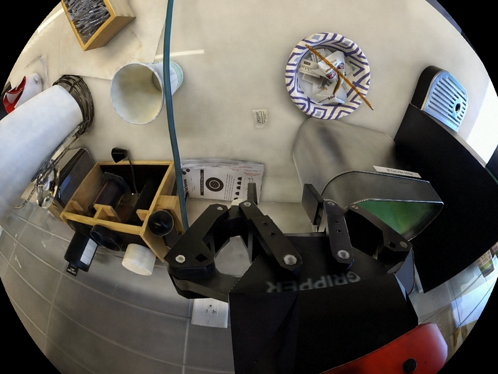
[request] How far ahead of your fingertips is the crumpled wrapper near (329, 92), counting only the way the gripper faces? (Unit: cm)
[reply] 15 centimetres
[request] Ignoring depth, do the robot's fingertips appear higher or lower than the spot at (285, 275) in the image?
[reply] higher
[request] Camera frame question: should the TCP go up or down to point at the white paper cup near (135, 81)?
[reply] up
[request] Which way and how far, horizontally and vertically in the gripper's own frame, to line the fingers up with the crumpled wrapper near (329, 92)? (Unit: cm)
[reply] right 11 centimetres / up 12 centimetres
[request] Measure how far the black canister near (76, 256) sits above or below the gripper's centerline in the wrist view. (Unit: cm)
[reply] down 15 centimetres
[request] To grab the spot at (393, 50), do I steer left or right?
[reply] right
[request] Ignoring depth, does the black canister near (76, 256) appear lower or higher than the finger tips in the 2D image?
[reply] lower
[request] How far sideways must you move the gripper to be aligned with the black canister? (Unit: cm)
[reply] left 38 centimetres
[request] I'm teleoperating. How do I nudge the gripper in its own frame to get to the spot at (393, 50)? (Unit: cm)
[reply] right 25 centimetres / up 23 centimetres / forward 13 centimetres
